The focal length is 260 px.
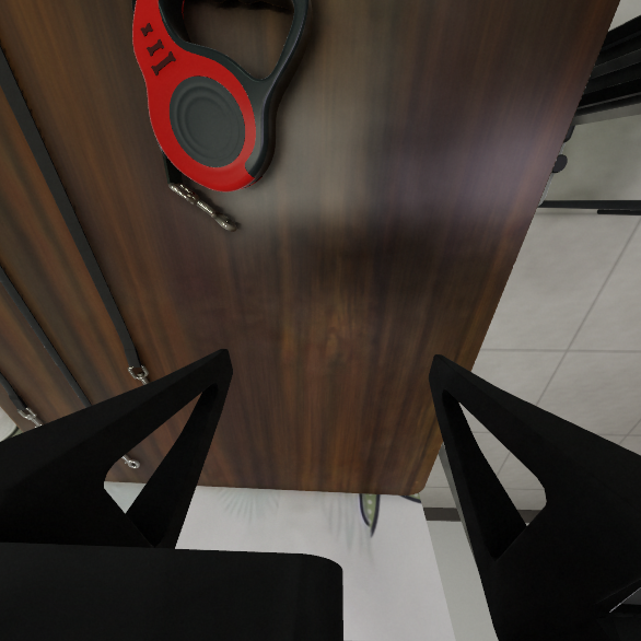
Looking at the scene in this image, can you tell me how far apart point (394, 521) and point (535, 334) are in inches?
44.12

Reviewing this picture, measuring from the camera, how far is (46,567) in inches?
1.40

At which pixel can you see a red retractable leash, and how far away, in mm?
(208, 117), 155 mm

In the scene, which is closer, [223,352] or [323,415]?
[223,352]

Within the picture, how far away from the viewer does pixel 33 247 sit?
0.25 m

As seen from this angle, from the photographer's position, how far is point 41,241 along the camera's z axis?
0.24 meters

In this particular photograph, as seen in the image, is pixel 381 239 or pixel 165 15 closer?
pixel 165 15

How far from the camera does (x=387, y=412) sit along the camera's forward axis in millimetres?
335

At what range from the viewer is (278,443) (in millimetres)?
382

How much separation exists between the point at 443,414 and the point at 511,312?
122.9 cm

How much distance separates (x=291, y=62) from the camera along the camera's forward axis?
14.5cm

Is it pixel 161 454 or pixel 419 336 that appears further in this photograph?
pixel 161 454

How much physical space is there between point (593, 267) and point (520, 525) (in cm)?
133.8

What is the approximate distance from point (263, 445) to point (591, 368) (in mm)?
1599

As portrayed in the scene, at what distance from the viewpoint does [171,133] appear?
0.531 ft

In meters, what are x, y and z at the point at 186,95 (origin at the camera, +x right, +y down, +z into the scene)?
(-0.078, -0.133, 0.150)

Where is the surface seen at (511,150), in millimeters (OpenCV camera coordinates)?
(142, -126, 177)

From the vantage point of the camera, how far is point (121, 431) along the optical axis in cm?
6.3
